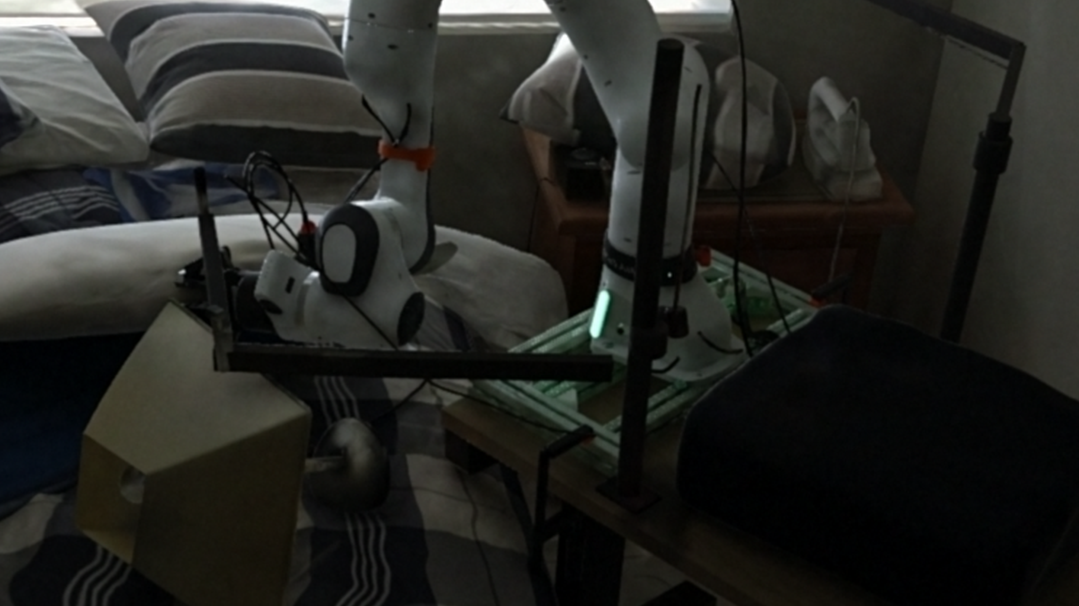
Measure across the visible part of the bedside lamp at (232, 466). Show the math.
True size ≈ 25.6 cm
Edges: (157, 584), (284, 386)
Size in pixels = √((284 − 157)² + (584 − 386)²) = 235 px
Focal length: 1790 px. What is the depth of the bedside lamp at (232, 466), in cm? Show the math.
Distance from the camera = focal length × true size ÷ size in pixels = 1790 × 25.6 ÷ 235 = 195.0 cm
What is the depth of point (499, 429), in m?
2.33
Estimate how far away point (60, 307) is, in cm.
223.0
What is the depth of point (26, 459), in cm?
225.7
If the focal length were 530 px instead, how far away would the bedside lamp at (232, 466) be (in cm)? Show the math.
Distance from the camera = focal length × true size ÷ size in pixels = 530 × 25.6 ÷ 235 = 57.7 cm
